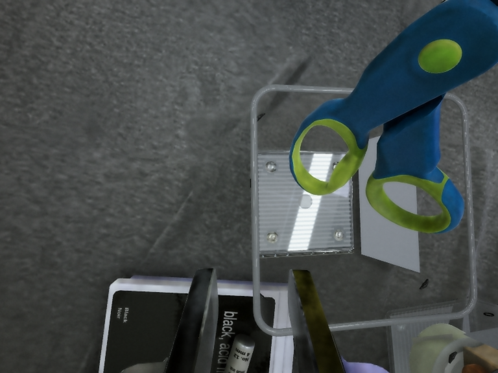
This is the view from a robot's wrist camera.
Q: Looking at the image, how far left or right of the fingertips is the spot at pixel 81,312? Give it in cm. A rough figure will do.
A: left: 11
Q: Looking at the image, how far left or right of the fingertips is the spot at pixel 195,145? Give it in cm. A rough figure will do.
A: left: 4
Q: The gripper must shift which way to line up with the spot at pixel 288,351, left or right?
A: right
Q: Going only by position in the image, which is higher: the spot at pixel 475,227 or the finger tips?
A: the spot at pixel 475,227
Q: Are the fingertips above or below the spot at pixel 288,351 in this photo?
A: above
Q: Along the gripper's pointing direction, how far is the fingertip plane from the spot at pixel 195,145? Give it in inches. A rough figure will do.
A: 4
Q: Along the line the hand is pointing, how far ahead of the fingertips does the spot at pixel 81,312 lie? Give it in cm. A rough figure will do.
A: 5
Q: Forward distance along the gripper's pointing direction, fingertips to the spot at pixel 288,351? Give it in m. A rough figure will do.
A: 0.04
